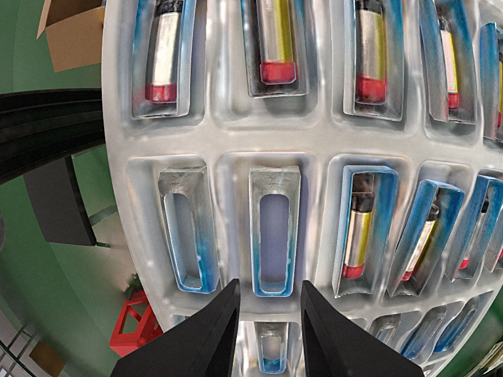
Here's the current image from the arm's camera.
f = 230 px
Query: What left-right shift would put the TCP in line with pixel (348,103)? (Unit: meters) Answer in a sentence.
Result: Seen from the wrist camera, pixel (348,103) is offset from the fingertips by 0.035m right.
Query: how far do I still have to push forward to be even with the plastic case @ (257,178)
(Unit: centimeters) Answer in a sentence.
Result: Along the gripper's pointing direction, the plastic case @ (257,178) lies ahead of the fingertips by 1.6cm.
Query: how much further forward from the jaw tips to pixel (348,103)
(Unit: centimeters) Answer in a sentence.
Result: The gripper's remaining advance to be level with pixel (348,103) is 1.7cm.
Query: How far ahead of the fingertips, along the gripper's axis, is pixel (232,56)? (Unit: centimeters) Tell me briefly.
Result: The axial distance from the jaws to pixel (232,56) is 3.3cm.
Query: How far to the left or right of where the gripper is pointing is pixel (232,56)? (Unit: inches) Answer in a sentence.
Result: The side offset from the fingertips to pixel (232,56) works out to 0.8in left.
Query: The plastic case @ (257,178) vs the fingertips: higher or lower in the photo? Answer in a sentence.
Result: The plastic case @ (257,178) is higher in the photo.
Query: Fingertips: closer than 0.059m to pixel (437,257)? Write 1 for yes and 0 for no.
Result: 0
